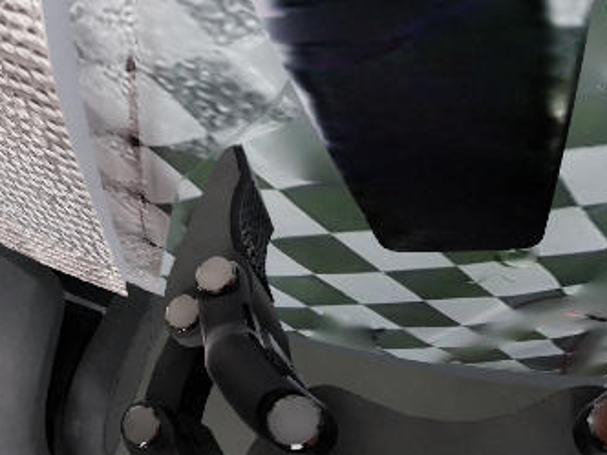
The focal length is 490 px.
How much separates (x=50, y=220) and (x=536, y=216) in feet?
0.717

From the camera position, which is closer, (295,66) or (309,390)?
(309,390)

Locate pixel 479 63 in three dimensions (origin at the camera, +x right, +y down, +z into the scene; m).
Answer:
(0.045, -0.042, 0.115)

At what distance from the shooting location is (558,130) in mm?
127

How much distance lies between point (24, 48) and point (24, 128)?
1.71 inches

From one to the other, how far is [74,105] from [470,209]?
14.8 centimetres

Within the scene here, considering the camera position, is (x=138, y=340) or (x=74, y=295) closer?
(x=138, y=340)

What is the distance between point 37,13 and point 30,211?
13.2 cm

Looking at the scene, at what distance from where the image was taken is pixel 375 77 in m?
0.127

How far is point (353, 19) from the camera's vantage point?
4.47 inches

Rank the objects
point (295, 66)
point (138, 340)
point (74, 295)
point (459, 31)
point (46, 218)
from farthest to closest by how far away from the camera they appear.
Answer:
point (74, 295) > point (138, 340) > point (46, 218) > point (295, 66) > point (459, 31)

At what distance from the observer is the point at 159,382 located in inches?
3.68

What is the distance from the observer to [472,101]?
126 mm

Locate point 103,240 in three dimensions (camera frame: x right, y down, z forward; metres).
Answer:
(-0.097, 0.010, 0.226)

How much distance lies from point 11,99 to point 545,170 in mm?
185

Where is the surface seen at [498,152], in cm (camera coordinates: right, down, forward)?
(5.9, -2.2, 13.9)

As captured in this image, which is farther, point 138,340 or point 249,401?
point 138,340

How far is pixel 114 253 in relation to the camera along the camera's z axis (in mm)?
249

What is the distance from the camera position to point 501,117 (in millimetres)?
128

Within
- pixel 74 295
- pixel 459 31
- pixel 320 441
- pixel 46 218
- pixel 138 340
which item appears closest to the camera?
pixel 320 441

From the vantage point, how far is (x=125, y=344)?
1.430ft

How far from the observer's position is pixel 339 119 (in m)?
0.142

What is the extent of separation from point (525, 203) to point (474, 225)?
0.022 metres
